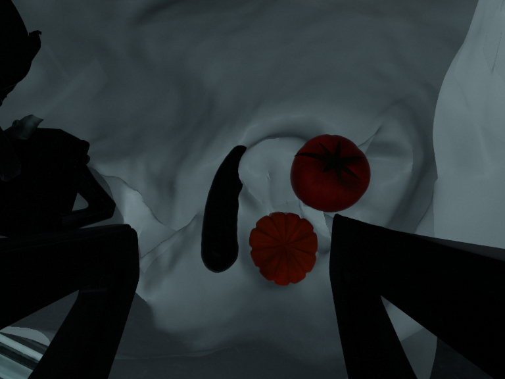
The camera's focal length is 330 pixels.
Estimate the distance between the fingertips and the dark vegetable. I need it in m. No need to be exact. 0.25 meters
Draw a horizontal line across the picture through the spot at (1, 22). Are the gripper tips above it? no
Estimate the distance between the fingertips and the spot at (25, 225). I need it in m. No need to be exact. 0.15 meters
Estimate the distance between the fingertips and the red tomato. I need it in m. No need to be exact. 0.24 meters
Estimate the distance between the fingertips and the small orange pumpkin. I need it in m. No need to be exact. 0.23 meters
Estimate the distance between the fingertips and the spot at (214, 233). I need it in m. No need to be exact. 0.24 meters
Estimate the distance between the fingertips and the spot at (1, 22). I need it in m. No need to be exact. 0.12 meters
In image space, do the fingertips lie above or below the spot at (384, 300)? above
